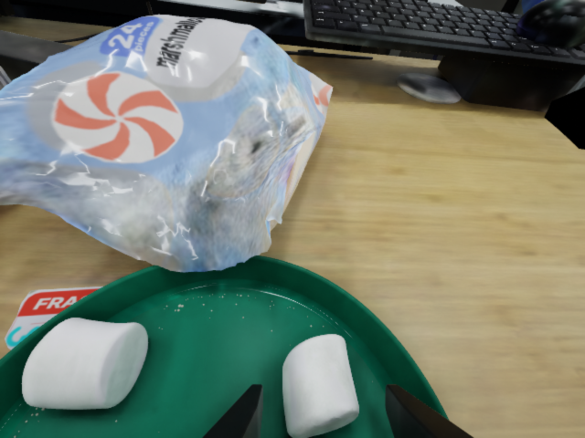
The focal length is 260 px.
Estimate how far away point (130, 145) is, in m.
0.126
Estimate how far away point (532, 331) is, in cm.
15.1
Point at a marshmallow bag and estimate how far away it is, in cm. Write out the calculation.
Position in the image: (127, 162)
Opposite edges: (23, 74), (297, 183)
Size in the image = √((297 − 23)² + (183 − 74)²) = 295 px
Real size ≈ 13.3 cm
Distance from the camera = focal length × real size ÷ size in the image = 260 × 13.3 ÷ 295 = 11.7 cm
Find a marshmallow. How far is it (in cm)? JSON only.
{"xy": [331, 403], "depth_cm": 9.0}
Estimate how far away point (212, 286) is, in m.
0.143
